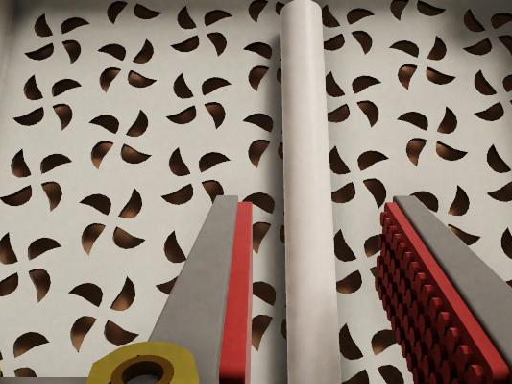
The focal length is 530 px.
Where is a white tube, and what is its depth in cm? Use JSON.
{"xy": [322, 354], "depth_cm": 11.8}
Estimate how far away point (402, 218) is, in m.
0.10
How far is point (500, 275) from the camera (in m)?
0.14
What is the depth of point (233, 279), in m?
0.08
